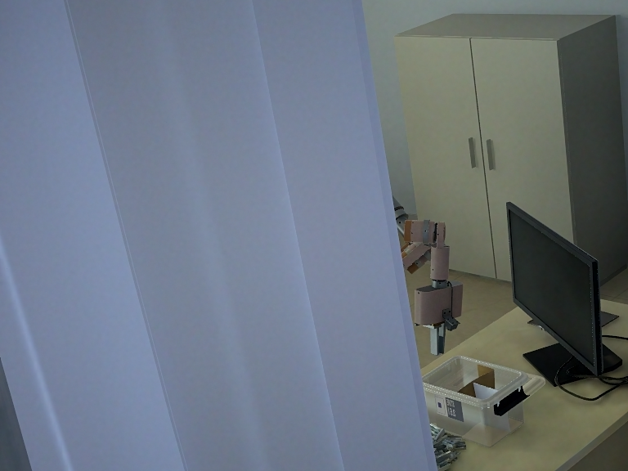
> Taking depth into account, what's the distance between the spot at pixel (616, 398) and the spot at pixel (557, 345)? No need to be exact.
Around 0.3 m, point to point.
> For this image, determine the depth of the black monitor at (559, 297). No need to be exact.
It's roughly 2.9 m from the lens.
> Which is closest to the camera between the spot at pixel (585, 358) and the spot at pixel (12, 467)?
The nearer one is the spot at pixel (12, 467).
